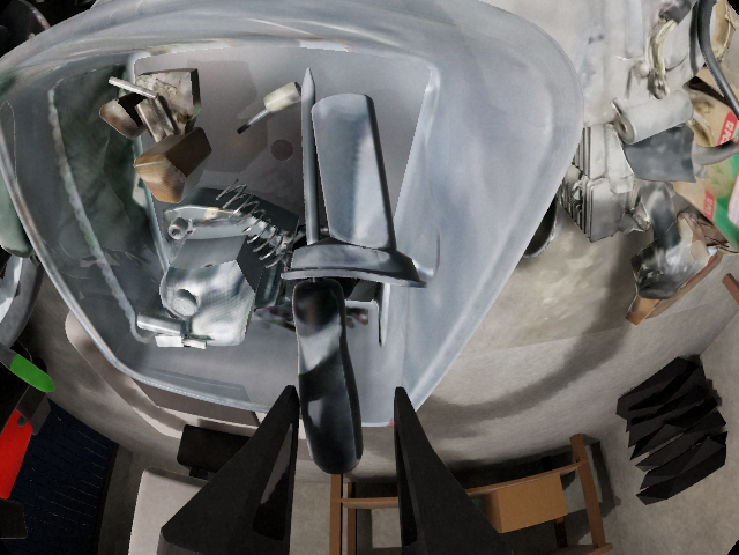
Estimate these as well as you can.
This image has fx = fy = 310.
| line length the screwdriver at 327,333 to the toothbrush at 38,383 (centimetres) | 18.9 |
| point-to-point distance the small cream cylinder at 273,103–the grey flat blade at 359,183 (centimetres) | 4.8 |
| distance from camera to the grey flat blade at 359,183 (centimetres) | 9.1 |
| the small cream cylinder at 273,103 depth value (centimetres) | 9.8 |
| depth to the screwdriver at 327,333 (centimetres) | 10.8 |
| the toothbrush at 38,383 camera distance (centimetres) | 10.3 |
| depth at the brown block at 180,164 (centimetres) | 8.6 |
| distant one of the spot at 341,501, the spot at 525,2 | spot at 341,501 |
